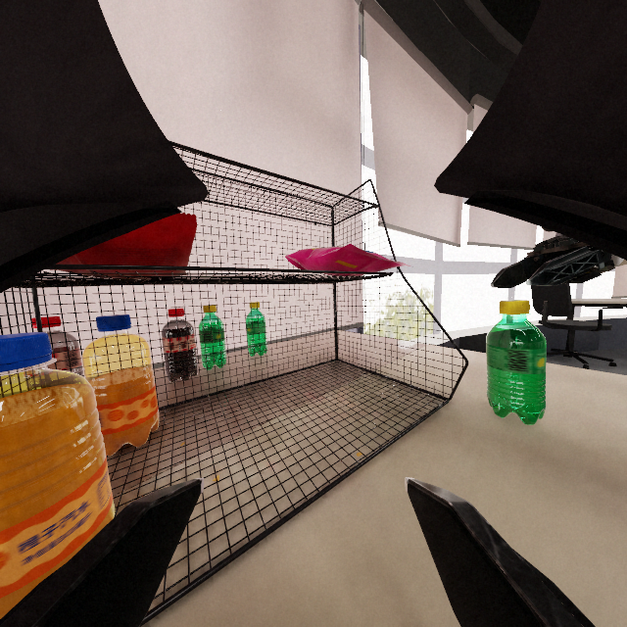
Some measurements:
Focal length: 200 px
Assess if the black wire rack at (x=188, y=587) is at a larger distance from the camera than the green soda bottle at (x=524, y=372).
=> No.
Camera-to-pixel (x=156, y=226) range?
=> 163 mm.
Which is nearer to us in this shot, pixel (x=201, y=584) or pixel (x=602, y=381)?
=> Pixel (x=201, y=584).
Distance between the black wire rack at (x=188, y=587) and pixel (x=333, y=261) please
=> 330 mm.
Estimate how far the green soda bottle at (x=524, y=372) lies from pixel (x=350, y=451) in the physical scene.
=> 240 mm.
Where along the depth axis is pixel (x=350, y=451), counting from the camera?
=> 232 mm.
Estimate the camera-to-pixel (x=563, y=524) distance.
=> 154 mm.
